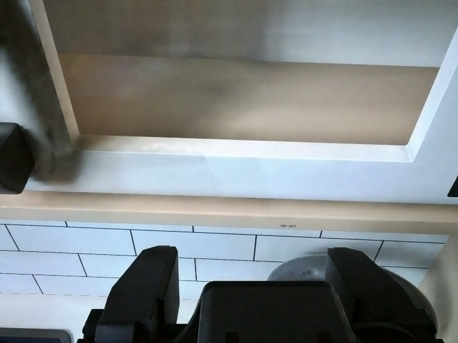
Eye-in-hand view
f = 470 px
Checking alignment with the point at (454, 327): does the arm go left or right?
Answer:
right
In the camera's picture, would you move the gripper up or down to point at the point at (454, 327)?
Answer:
down
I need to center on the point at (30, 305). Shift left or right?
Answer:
left
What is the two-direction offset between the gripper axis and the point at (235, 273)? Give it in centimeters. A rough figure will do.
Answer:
0 cm left, 13 cm down
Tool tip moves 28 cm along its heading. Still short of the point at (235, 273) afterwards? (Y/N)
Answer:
N
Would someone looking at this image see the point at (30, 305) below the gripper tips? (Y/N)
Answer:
Y
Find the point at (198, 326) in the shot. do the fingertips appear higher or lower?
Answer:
higher
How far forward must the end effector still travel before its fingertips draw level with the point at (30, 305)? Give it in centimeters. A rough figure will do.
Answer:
22 cm
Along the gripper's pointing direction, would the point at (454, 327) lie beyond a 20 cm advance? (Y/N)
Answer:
N
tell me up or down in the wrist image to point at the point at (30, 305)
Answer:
down
